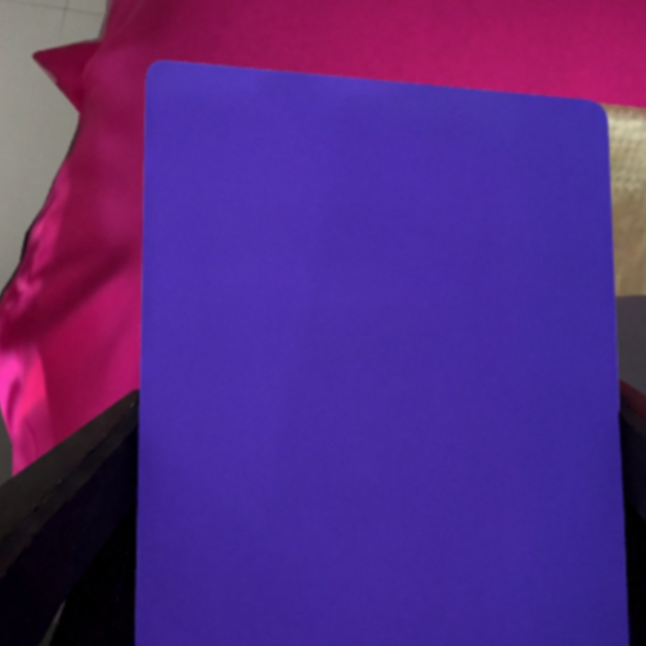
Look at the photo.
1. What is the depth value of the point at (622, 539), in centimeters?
8.3
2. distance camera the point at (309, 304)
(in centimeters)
8.6
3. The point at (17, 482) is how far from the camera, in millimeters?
74
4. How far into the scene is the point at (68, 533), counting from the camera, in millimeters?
70
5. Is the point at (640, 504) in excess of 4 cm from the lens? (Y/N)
Y
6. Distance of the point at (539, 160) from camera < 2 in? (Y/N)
N
